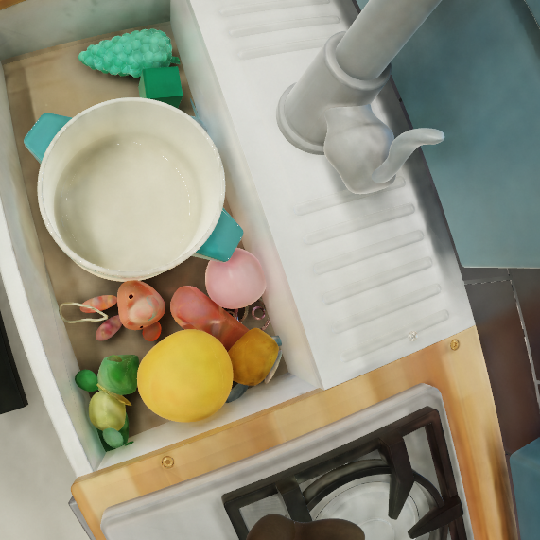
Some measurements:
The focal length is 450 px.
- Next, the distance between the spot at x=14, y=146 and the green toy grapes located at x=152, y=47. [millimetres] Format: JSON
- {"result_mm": 130}
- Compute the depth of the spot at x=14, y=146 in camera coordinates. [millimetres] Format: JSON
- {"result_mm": 303}
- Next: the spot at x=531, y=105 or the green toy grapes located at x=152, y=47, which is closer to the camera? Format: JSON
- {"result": "spot at x=531, y=105"}
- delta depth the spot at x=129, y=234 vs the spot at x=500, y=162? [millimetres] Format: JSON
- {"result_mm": 155}
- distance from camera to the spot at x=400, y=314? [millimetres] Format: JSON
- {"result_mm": 271}
